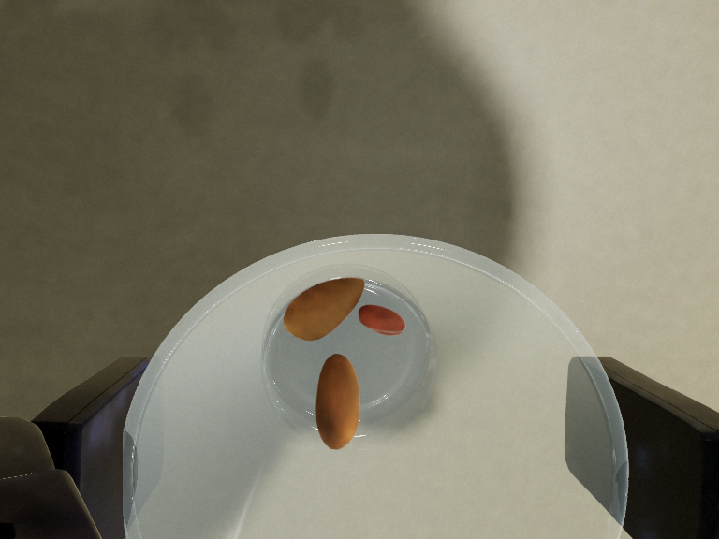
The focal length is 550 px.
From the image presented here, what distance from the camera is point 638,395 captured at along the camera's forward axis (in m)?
0.082

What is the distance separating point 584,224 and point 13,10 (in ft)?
0.723

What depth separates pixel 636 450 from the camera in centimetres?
8.3

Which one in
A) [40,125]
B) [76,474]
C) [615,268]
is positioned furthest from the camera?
[615,268]

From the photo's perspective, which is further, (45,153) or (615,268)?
(615,268)

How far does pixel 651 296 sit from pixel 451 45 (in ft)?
0.396

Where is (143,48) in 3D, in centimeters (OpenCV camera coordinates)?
(-7.7, -7.9, 19.0)

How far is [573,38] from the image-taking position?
20.5 centimetres

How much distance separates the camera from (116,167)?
0.634 feet

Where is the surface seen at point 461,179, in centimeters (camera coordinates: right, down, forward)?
(3.7, -3.3, 20.6)

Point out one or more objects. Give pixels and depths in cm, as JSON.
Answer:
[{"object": "almond", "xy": [339, 422], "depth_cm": 14.2}, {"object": "reddish-brown oval food", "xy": [393, 325], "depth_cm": 14.0}]

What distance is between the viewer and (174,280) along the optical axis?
19.9cm

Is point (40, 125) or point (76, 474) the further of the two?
point (40, 125)

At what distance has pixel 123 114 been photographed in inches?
7.54

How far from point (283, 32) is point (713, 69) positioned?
6.21 inches

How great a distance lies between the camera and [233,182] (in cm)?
19.8

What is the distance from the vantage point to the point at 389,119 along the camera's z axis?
201 mm

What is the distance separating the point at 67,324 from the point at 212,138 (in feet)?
0.287
